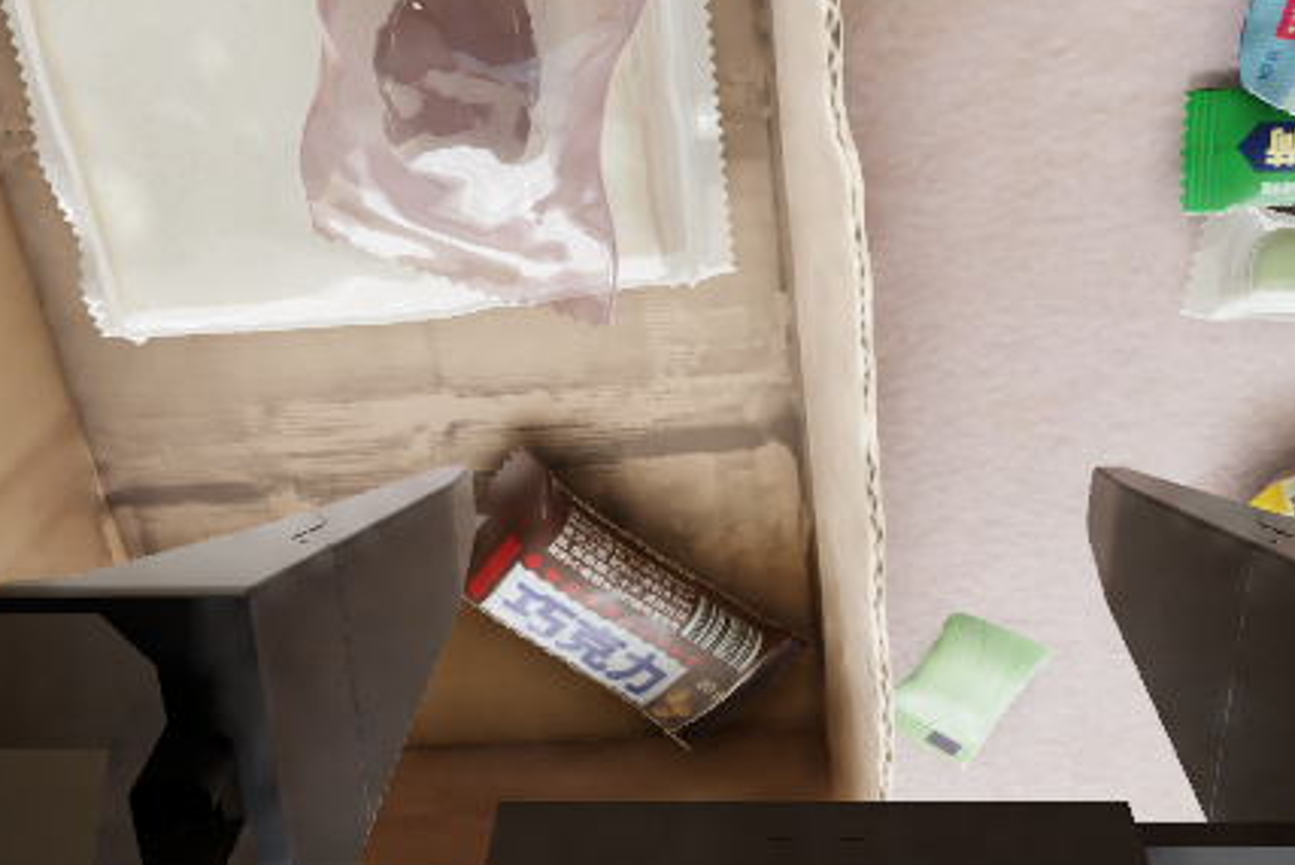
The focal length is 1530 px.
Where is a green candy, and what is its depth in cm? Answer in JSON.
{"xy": [1272, 283], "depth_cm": 31.2}
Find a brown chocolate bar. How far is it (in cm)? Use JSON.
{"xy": [535, 563], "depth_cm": 33.0}
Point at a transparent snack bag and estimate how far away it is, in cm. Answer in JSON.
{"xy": [483, 125], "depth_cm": 24.7}
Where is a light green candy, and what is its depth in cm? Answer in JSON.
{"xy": [950, 696], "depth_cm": 36.8}
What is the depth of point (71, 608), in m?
0.14
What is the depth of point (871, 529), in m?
0.28
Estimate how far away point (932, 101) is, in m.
0.31
